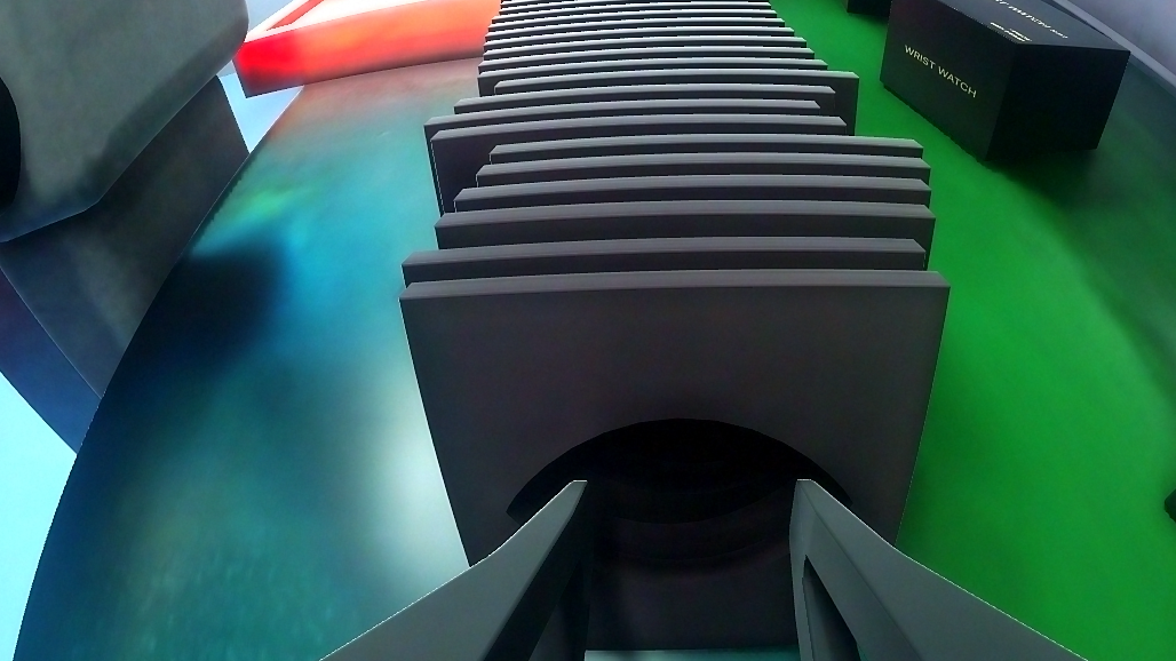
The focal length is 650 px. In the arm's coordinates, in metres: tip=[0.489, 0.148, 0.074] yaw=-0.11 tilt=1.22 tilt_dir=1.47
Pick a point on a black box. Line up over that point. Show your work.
Black box: pixel (1051, 64)
Going straight down, the gripper lands at: (691, 561)
Error right in the picture ~ 0.176 m
Error up in the picture ~ 0.220 m
Picture right, in the arm's axes = (cos(yaw), sin(yaw)) = (cos(-0.11), sin(-0.11)) = (0.994, -0.110)
Picture up, in the arm's axes = (-sin(yaw), cos(yaw)) = (0.110, 0.994)
Move = error right * picture right + error up * picture up = 0.176 * (0.994, -0.110) + 0.220 * (0.110, 0.994) = (0.199, 0.199) m
Target = tip + move = (0.489, 0.148) + (0.199, 0.199) = (0.688, 0.347) m
Length of the move = sqrt(0.199**2 + 0.199**2) = 0.281 m
Lined up before moving (within 0.02 m)? 0.281 >= 0.02, so no
